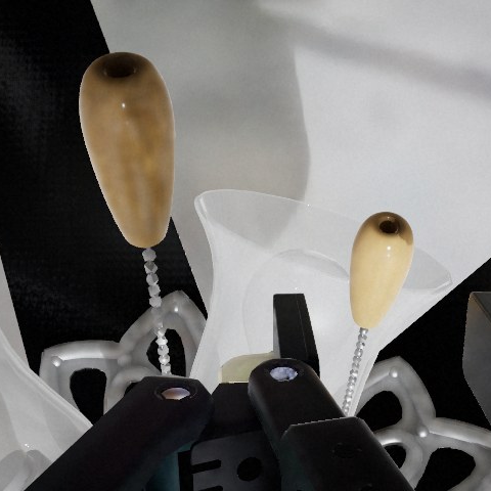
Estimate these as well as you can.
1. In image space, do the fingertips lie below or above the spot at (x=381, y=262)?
Below
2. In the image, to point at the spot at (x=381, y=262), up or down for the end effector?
Up
